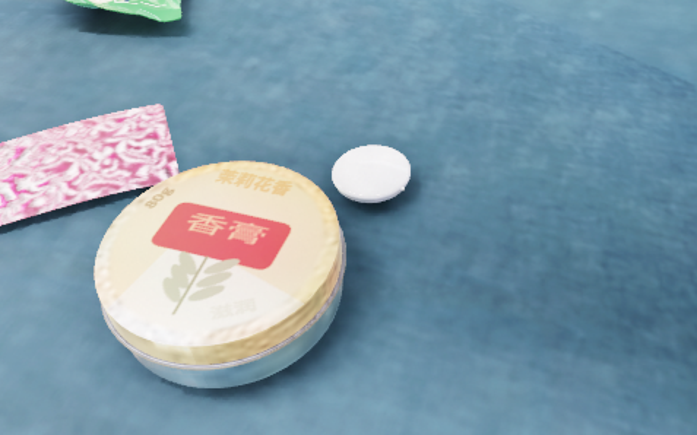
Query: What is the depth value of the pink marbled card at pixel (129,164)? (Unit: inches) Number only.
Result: 11.3
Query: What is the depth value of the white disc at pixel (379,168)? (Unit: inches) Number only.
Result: 10.3
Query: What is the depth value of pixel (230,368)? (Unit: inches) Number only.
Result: 8.1
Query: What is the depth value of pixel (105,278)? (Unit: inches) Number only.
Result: 8.4
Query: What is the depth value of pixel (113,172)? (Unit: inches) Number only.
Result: 11.1
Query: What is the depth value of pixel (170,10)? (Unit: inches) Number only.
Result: 14.0
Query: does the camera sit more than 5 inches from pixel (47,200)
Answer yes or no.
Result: yes
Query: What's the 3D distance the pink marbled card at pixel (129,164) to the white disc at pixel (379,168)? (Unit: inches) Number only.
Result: 4.0
